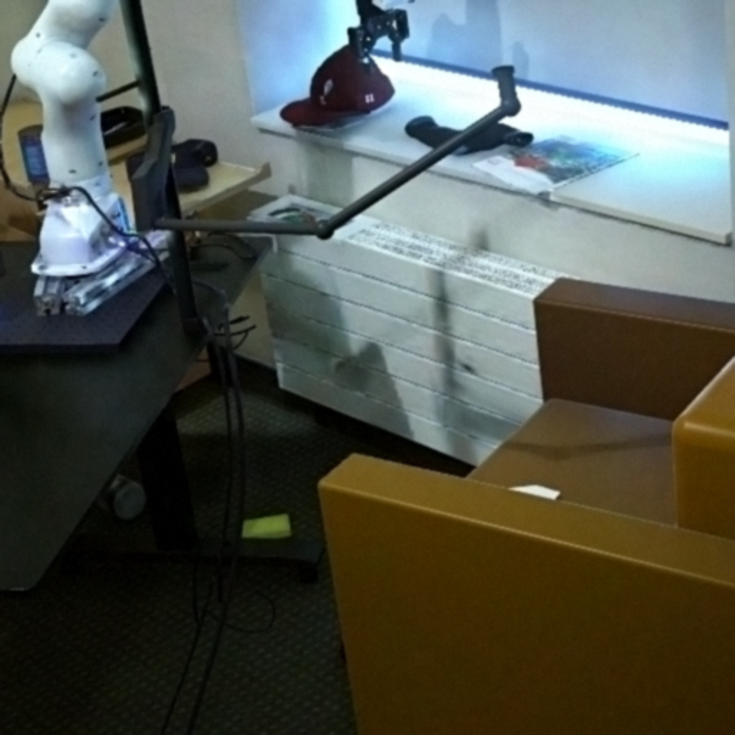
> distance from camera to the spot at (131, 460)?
423 centimeters
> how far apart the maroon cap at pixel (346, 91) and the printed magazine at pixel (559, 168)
59 centimeters
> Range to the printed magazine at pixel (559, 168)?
344 centimeters
